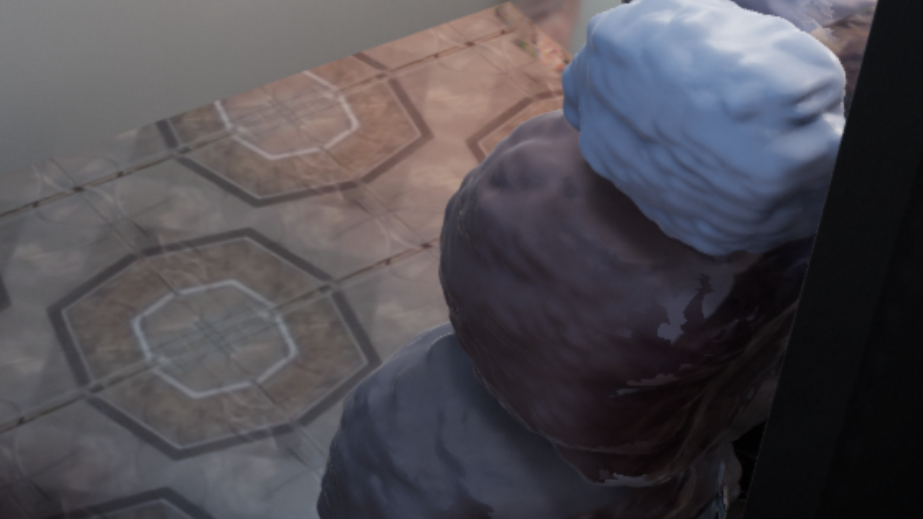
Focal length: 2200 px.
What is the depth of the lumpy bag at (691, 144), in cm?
258.1
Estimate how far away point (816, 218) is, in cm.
253.0
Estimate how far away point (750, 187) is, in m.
2.426
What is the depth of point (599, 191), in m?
2.650
